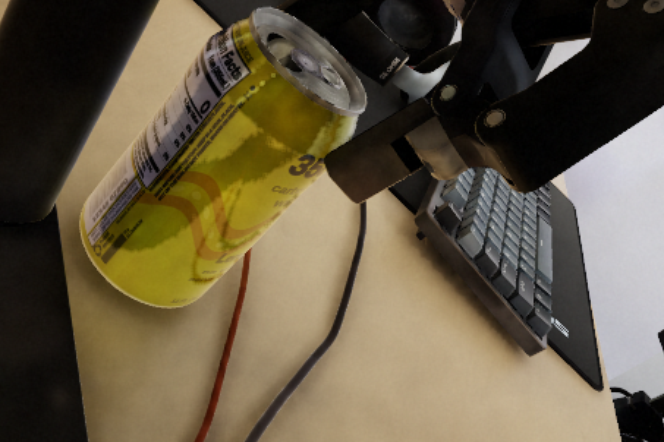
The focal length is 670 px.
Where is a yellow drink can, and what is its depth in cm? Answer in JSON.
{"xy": [266, 145], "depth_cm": 22.5}
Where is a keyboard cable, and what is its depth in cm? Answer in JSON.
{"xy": [255, 433], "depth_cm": 25.4}
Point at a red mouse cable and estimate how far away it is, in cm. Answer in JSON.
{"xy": [205, 423], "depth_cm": 25.7}
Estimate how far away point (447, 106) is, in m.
0.191
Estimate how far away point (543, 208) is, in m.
0.665
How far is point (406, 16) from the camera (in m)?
0.748
